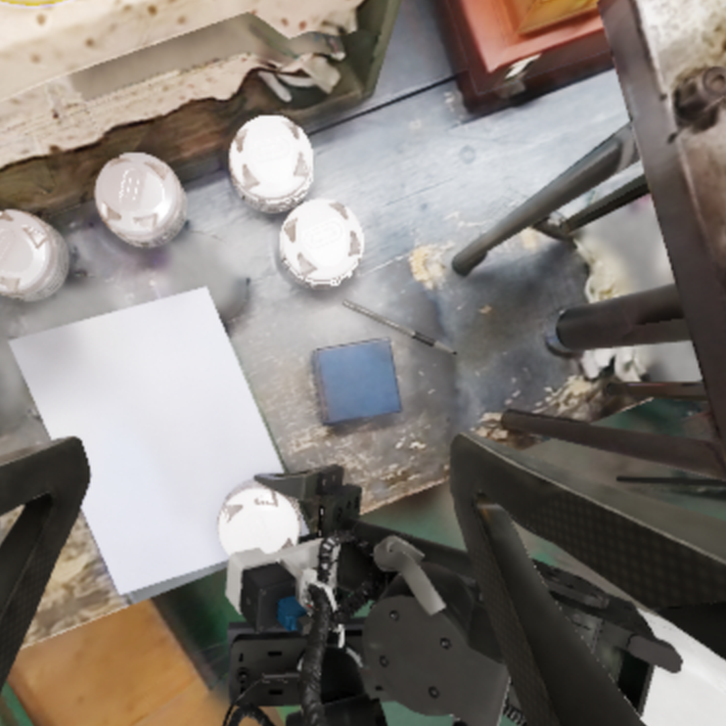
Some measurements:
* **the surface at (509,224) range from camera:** 32.9 cm.
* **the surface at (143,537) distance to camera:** 32.7 cm.
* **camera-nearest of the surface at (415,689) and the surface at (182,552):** The surface at (415,689).
